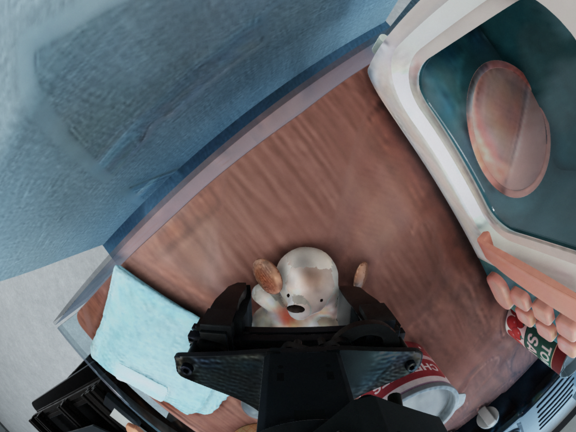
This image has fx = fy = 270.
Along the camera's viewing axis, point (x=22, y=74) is 7.9cm out.
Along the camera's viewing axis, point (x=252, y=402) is 9.6cm out.
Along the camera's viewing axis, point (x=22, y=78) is 8.1cm out.
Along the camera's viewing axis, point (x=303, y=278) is 13.8cm out.
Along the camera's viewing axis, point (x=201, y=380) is 9.3cm out.
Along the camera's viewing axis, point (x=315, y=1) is 19.5cm out.
